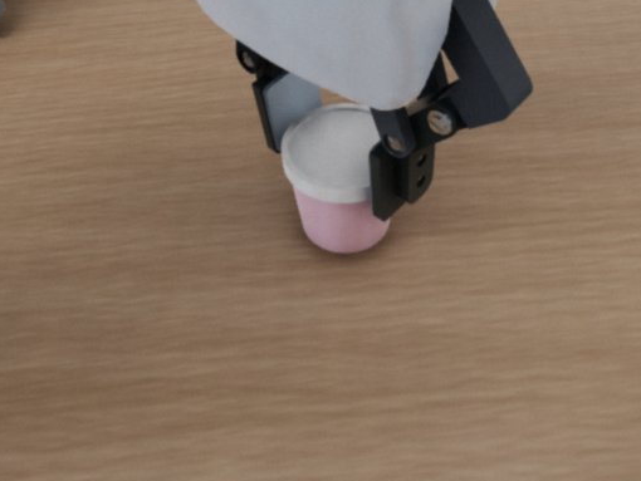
Which is the far one, point (x=231, y=303) or point (x=142, y=86)? -> point (x=142, y=86)
camera to point (x=625, y=141) distance pls
Report lengths in centimeters. -> 33.0
Find the depth of point (x=165, y=472). Report lengths in centimeters. -> 22.9
Compute the norm of the vector from point (x=219, y=421) to point (x=332, y=378). Report lengths in centimeters. -> 5.1
So how far away from us is point (x=18, y=333) in this picture? Report lengths in centimeters. -> 27.3
Estimate depth: point (x=332, y=378). Report lengths in centimeters. -> 25.0
How far is point (x=219, y=421) from me, looking through this camera? Report lengths in centimeters. -> 24.1
